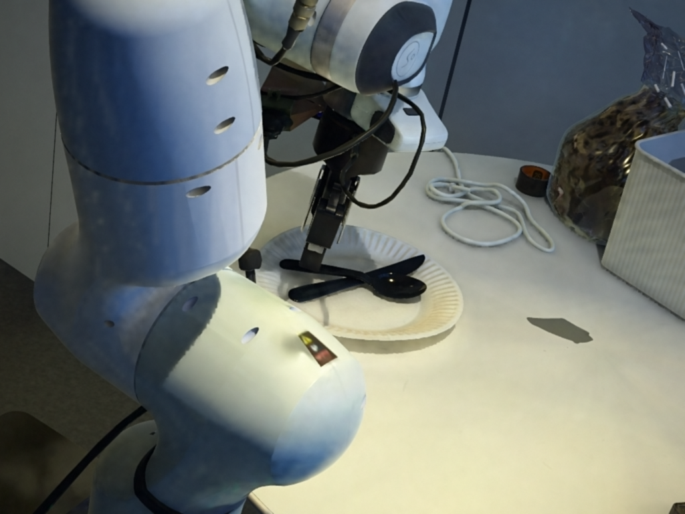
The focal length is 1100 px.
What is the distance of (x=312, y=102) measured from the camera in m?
1.05

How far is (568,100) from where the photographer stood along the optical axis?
1.84 meters

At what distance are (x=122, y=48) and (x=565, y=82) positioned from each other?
55.89 inches

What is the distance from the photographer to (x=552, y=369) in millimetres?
1114

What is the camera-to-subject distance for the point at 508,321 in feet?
3.86

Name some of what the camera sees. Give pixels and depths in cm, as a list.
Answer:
- dark tape roll (535, 176): 148.4 cm
- knife (304, 293): 112.9 cm
- black spoon (393, 290): 117.4 cm
- white cable (460, 181): 143.2 cm

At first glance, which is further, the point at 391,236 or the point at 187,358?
the point at 391,236

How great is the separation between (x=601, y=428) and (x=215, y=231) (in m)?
0.57

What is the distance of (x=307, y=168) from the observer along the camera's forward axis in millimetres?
1400

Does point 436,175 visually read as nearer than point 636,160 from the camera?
No

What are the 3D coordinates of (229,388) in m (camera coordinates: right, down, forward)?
(-0.068, 0.080, 0.664)

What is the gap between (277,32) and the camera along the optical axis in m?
0.94

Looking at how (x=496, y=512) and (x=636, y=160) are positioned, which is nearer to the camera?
(x=496, y=512)

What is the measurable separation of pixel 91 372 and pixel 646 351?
5.861 ft

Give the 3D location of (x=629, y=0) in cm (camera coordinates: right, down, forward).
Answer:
(45.3, -40.4, 172.7)

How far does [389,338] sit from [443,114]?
1.01m

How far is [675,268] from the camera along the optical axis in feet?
4.07

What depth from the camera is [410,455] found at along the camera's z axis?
3.134 ft
